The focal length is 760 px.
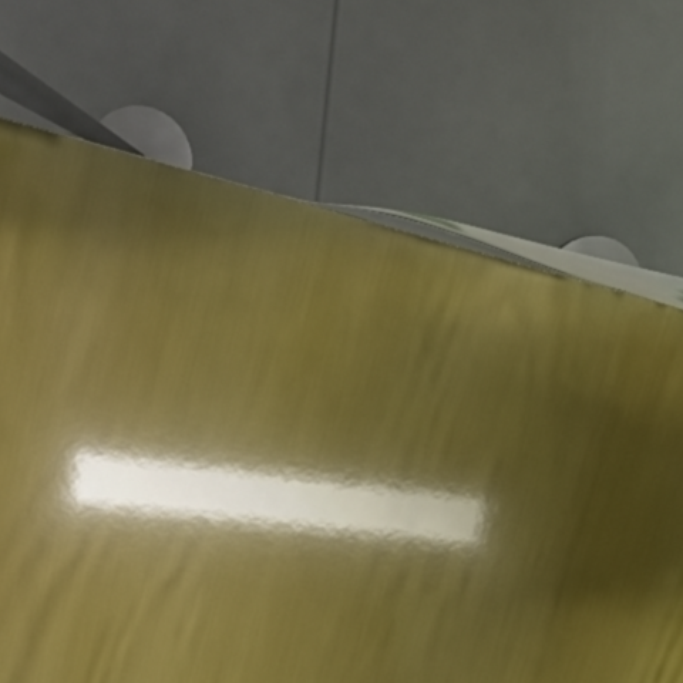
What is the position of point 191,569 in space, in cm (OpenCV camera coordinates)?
(-6.1, 9.1, 30.2)

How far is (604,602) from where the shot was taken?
328mm

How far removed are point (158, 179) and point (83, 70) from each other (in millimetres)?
780

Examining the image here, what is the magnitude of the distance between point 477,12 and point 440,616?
888mm

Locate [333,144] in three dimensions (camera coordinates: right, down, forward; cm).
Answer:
(-1.4, -26.2, 100.9)

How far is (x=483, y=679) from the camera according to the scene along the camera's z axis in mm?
326

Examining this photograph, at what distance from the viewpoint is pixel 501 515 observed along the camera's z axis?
316 millimetres

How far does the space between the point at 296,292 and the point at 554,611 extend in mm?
170

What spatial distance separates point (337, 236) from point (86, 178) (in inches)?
3.80

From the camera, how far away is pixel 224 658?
309mm

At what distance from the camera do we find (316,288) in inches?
11.46

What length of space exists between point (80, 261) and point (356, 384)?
0.116 m

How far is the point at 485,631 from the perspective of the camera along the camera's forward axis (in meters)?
0.323

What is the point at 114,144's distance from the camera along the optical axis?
0.725m

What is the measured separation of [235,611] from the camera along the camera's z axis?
1.007 ft

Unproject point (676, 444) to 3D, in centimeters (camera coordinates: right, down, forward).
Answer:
(13.3, 4.1, 32.1)

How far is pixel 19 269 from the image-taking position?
0.275 metres

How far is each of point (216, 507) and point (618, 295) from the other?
0.178 m
